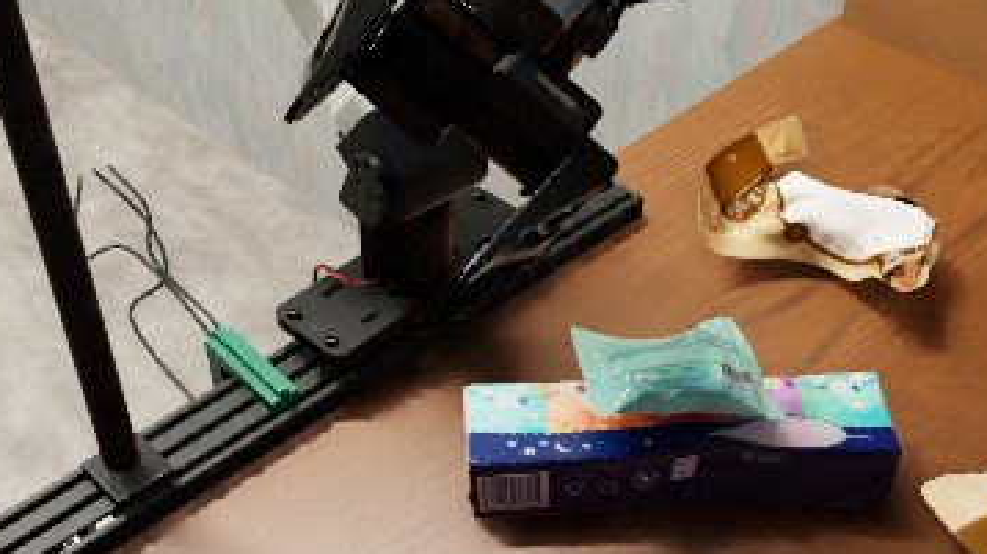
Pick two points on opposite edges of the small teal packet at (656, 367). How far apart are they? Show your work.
Real span ≈ 11.1 cm
Edges: (581, 367), (757, 367)
Span in the image = 757 − 581 = 176 px
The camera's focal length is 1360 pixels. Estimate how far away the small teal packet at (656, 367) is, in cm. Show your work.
Distance from the camera = focal length × real span ÷ span in the image = 1360 × 11.1 ÷ 176 = 85.8 cm
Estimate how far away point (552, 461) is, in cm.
83.1
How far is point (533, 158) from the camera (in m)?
0.64
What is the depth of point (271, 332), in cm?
208.5
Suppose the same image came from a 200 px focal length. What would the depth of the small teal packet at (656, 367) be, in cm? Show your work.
Distance from the camera = focal length × real span ÷ span in the image = 200 × 11.1 ÷ 176 = 12.6 cm
